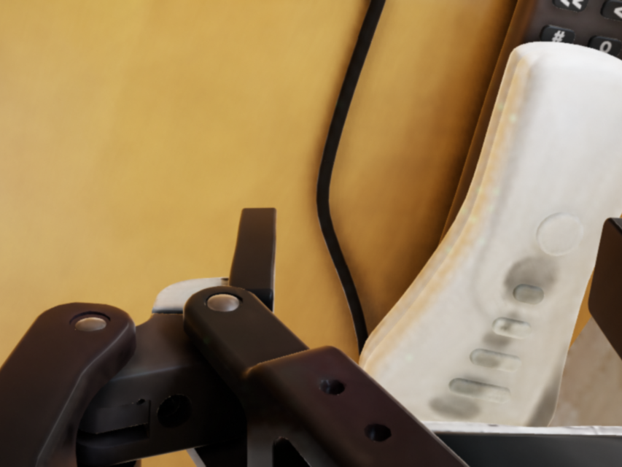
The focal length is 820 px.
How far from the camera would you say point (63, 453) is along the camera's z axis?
3.72 inches

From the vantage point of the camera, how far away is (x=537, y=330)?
26.2 centimetres

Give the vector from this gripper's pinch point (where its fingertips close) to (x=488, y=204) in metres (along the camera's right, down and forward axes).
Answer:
(0.027, -0.010, 0.070)

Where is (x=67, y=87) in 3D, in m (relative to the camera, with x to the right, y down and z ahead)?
(-0.078, -0.047, 0.261)

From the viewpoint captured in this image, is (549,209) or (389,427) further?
(549,209)

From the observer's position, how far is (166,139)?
27.3 centimetres

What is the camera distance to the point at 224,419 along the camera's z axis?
0.399 ft

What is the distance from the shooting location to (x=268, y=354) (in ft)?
0.353

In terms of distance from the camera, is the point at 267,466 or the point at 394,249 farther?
the point at 394,249

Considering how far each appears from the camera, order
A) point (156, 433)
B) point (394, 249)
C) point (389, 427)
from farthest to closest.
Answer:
point (394, 249)
point (156, 433)
point (389, 427)

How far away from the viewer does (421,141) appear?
0.282m

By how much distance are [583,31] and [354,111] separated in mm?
75

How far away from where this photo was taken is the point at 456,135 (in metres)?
0.282

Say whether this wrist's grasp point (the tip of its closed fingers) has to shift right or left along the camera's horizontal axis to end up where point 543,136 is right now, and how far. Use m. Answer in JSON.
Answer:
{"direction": "right", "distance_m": 0.040}

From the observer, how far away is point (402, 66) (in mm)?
269

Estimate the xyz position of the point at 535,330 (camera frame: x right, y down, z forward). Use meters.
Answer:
(0.071, 0.031, 0.262)

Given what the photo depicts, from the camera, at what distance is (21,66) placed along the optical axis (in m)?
0.256

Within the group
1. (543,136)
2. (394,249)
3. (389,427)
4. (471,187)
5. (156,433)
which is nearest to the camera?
(389,427)

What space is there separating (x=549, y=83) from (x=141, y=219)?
14.4cm

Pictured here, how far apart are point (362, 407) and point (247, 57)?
0.188m

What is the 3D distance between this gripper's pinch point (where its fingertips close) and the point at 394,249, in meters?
0.129

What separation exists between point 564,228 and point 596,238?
14 millimetres

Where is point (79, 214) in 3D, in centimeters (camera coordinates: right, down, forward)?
(-8.1, -0.7, 28.3)

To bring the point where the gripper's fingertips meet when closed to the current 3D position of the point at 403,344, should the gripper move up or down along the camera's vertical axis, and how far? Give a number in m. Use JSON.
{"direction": "down", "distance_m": 0.034}

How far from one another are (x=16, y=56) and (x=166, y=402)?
172mm

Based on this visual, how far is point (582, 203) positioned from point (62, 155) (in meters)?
0.166

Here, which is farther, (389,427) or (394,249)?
(394,249)
